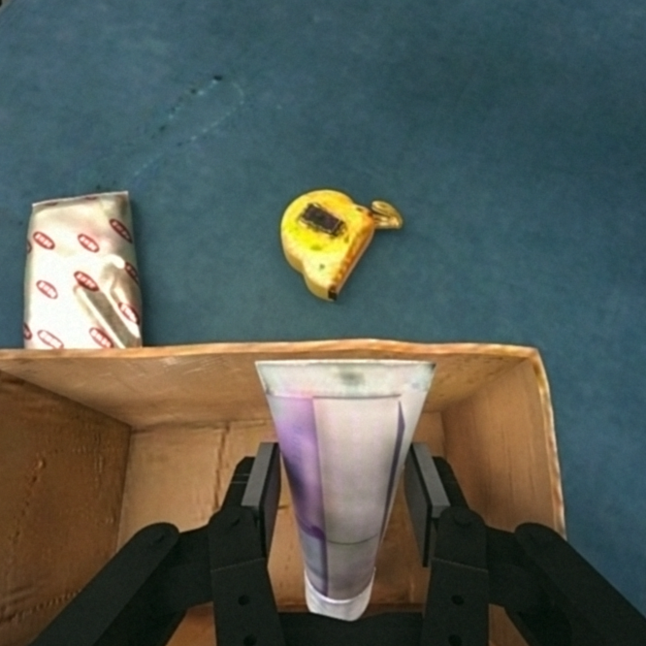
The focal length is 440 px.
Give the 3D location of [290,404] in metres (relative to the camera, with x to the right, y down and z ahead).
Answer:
(-0.010, 0.026, 0.141)

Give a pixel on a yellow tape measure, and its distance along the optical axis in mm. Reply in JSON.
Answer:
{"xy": [323, 217], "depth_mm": 333}

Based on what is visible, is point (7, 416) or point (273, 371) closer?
point (273, 371)

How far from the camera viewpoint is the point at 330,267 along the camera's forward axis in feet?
1.076

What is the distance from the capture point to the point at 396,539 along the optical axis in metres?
0.291

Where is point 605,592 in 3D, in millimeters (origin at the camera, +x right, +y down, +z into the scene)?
(62, 59, 95)

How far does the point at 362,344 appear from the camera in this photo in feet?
0.575

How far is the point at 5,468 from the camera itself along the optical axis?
203 mm

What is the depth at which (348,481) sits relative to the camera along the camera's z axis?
0.152m

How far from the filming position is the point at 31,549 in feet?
0.725

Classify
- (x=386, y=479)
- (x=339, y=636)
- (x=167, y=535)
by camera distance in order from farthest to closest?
(x=386, y=479), (x=167, y=535), (x=339, y=636)

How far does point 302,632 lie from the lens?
0.088 meters

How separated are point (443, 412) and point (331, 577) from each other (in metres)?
0.156

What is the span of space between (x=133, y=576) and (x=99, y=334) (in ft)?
0.846

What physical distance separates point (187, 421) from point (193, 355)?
0.499 feet

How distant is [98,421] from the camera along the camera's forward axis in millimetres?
272

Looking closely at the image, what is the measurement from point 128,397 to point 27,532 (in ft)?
0.255

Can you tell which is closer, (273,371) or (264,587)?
(264,587)
